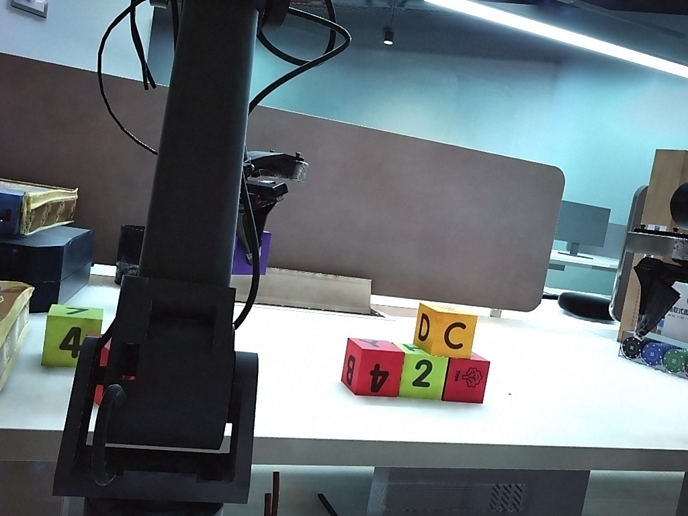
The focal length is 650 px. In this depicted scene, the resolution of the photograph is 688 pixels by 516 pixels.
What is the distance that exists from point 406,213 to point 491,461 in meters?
0.748

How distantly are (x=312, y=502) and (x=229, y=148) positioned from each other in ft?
6.117

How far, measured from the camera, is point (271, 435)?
1.776ft

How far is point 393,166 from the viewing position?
1281 mm

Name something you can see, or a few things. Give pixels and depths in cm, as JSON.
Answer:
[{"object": "red letter block", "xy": [379, 358], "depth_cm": 69.1}, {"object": "yellow block", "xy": [440, 340], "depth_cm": 71.1}, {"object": "hatch cover", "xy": [350, 294], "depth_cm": 124.7}, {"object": "black pouch", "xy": [582, 304], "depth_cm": 160.7}, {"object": "green letter block", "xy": [420, 379], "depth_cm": 71.0}]

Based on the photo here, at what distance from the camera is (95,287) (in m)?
1.034

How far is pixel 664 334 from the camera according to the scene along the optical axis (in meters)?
1.186

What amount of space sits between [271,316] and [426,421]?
0.439 metres

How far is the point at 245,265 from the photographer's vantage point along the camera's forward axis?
28.64 inches

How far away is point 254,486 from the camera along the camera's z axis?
2066 millimetres

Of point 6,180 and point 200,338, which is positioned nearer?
point 200,338

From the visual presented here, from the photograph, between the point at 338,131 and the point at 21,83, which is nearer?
the point at 21,83

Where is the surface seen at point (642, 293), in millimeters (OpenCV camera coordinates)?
(359, 43, 781)

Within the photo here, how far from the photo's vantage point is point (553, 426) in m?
0.694

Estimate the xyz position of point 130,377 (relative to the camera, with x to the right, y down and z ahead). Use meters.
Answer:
(-0.181, 0.101, 0.553)

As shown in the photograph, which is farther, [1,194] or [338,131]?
[338,131]

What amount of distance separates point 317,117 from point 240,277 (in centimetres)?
33.1

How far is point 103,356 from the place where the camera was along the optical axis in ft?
1.779
